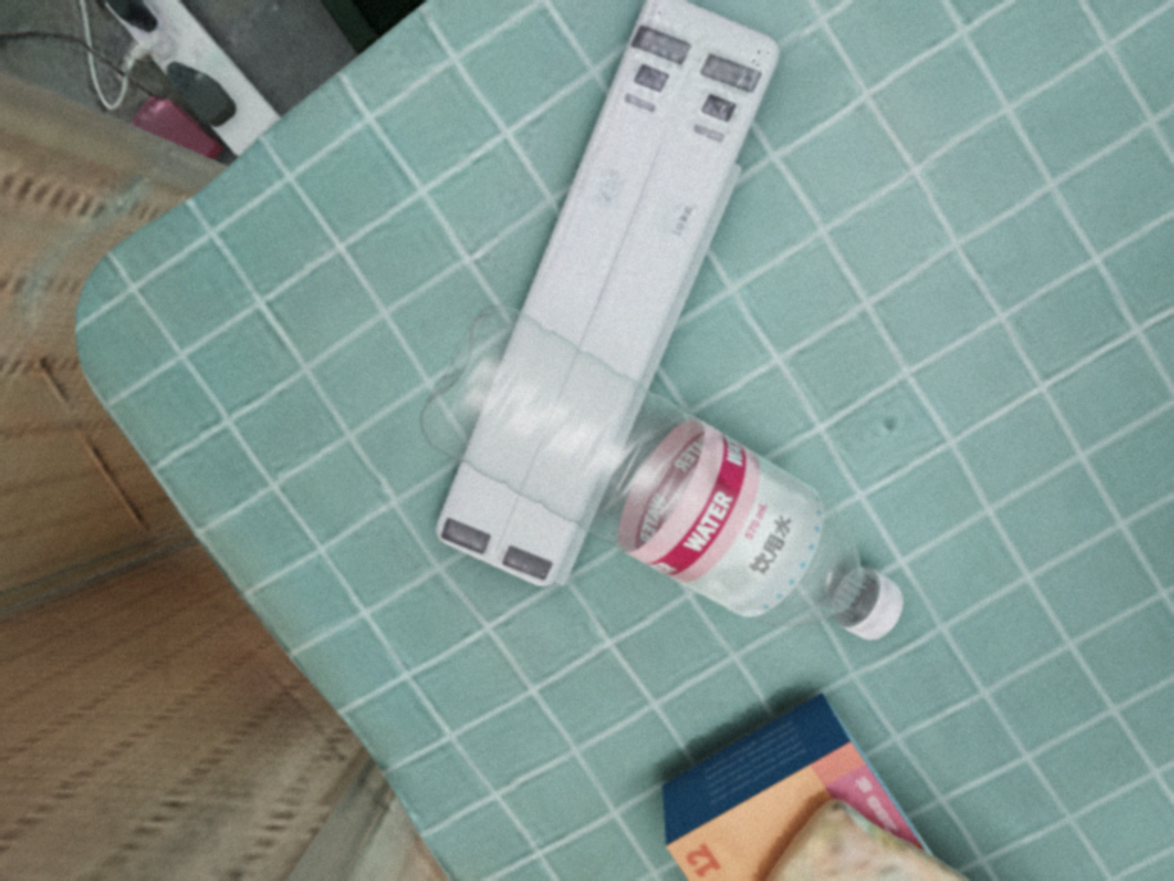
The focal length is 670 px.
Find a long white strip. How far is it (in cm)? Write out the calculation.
Location: (665, 195)
Edge pixels: (581, 160), (721, 216)
Size in the image = √((721 - 581)² + (216 - 160)²) = 151 px
Actual size ≈ 6.7 cm
Distance from the camera = focal length × actual size / size in the image = 670 × 6.7 / 151 = 29.7 cm
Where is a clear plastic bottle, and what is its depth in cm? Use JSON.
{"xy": [570, 427], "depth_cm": 24.4}
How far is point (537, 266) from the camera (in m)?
0.321
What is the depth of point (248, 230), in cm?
32.9
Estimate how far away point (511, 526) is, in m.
0.320
